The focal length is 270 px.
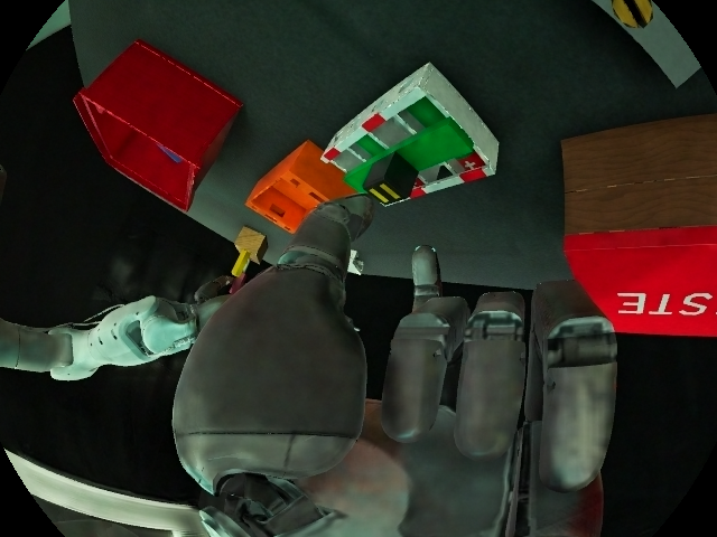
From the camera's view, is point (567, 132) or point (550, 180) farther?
point (550, 180)

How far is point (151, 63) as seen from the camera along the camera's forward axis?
129 mm

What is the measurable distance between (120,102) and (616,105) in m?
0.31

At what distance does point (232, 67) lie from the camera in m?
0.15

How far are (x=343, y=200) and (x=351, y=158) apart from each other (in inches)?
3.88

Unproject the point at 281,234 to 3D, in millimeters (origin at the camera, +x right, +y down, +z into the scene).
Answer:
(-145, -65, 503)

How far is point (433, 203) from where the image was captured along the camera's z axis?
0.23 m

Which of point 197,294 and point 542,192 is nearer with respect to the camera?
point 542,192

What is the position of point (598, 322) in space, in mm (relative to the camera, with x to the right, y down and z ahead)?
(46, 10, 38)

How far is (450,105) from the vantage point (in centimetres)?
11.3

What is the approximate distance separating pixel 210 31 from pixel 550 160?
0.771 ft

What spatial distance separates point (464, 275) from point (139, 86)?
412 millimetres

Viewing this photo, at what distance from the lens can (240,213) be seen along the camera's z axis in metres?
0.47

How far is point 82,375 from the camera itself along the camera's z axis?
1.145 ft

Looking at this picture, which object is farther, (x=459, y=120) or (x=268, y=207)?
(x=268, y=207)

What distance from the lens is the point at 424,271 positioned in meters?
0.14

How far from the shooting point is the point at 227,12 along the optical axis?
0.327 ft

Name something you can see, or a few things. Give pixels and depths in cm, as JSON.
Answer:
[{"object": "box", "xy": [617, 165], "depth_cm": 8.0}]
